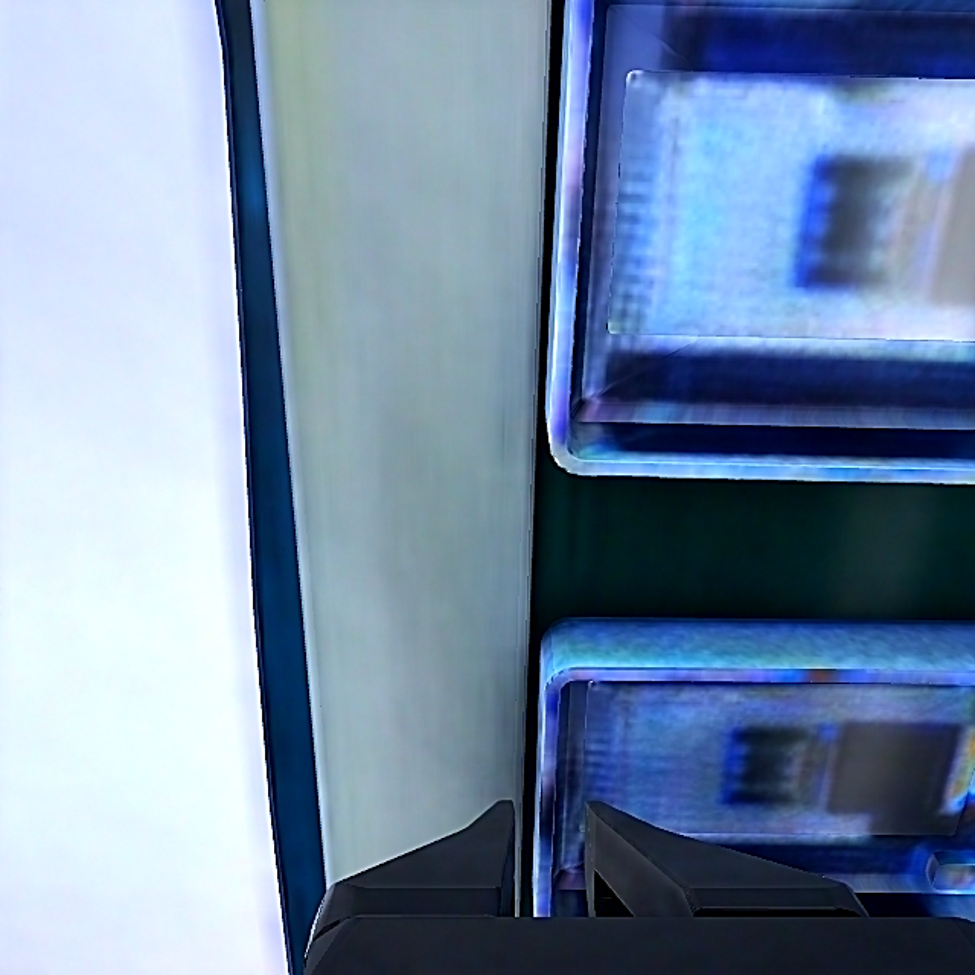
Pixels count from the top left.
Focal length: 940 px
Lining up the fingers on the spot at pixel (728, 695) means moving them 1.4 inches to the right and 0.9 inches up.
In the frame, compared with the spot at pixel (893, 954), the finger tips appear higher.
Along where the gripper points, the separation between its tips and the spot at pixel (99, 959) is 1.1 inches.
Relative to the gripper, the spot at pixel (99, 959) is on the left.
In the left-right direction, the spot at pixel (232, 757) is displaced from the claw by 2.4 inches to the left.
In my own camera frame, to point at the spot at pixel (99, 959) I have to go down.
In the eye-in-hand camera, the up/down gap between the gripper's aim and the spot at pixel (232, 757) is 0.4 inches up.
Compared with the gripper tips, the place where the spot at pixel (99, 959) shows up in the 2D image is lower.
